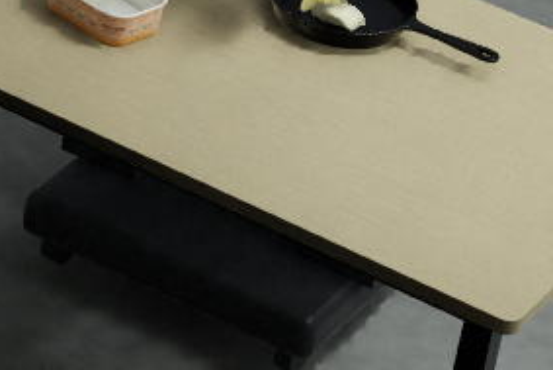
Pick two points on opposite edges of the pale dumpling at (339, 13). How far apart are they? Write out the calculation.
Real size ≈ 7.3 cm
Edges: (316, 5), (365, 23)
Size in pixels = √((365 - 316)² + (23 - 5)²) = 52 px
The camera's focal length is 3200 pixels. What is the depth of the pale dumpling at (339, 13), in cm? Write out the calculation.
Depth = focal length × real size / size in pixels = 3200 × 7.3 / 52 = 449.2 cm
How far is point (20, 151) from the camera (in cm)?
549.7
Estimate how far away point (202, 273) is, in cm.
500.3
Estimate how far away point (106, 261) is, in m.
5.093
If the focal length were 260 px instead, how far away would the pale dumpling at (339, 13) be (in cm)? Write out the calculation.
Depth = focal length × real size / size in pixels = 260 × 7.3 / 52 = 36.5 cm
